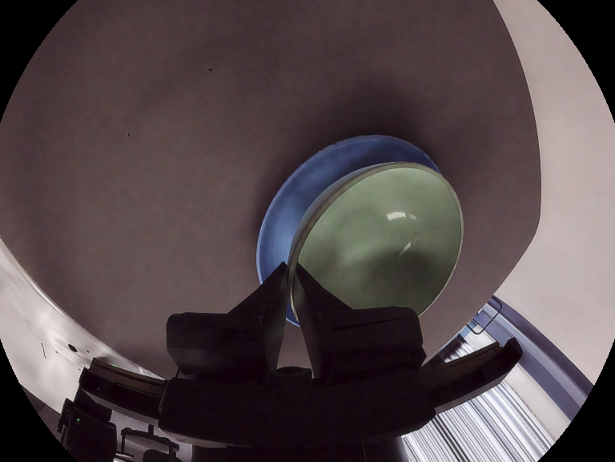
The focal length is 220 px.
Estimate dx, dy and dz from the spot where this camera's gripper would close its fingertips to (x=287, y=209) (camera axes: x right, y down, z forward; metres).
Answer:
(-0.006, -0.041, 0.043)

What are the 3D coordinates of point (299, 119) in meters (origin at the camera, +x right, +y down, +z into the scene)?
(-0.006, -0.085, 0.157)

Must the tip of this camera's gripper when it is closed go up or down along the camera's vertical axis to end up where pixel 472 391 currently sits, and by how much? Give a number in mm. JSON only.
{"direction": "down", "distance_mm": 30}

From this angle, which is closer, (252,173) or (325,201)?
(325,201)

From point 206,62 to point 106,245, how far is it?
7.09 inches

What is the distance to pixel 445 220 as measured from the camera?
0.490 ft

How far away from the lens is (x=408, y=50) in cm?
14.8

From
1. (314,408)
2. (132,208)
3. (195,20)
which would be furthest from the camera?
(132,208)

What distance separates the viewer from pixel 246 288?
0.672 ft

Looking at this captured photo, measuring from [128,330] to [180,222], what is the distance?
167 mm

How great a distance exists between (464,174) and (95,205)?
39.1 cm

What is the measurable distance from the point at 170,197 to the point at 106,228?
77 millimetres

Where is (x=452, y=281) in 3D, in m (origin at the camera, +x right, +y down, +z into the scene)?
(0.230, 0.079, 0.298)

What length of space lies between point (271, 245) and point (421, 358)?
0.148 meters

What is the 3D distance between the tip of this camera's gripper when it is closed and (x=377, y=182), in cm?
8.5

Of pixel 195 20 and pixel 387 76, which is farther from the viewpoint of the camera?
pixel 387 76

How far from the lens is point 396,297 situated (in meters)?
0.182

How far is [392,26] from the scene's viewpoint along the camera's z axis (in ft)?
0.443

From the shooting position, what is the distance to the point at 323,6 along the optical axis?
11.8 cm

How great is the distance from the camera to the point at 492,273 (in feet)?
1.121

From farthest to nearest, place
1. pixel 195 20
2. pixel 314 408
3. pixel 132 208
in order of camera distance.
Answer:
pixel 132 208 → pixel 195 20 → pixel 314 408

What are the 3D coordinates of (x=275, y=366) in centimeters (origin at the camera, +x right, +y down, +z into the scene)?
(-1.5, 6.4, 9.3)

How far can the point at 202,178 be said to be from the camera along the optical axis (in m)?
0.156

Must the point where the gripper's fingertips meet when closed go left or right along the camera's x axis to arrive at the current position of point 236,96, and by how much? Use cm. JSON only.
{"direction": "left", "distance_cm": 4.2}

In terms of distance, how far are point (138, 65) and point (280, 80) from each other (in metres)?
0.117

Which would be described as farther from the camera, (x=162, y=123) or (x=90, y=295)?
(x=90, y=295)

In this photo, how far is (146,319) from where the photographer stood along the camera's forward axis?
0.623ft
